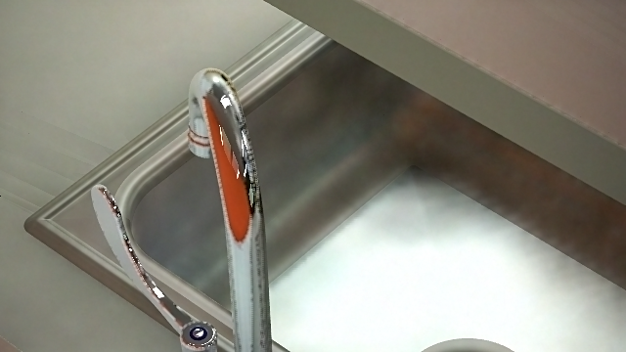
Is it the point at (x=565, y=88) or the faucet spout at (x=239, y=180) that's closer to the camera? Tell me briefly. The point at (x=565, y=88), I think.
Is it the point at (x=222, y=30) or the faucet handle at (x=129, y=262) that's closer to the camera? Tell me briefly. The faucet handle at (x=129, y=262), I think.
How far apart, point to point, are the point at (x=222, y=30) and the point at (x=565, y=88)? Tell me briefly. Just about 0.81 m.
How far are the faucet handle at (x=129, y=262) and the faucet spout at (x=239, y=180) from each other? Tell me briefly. Just about 0.19 m.
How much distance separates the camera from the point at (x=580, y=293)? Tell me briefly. It's 1.52 m away.
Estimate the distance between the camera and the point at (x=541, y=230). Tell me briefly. It's roughly 1.56 m from the lens.
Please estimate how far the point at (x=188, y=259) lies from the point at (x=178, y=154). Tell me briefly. Roughly 0.09 m.
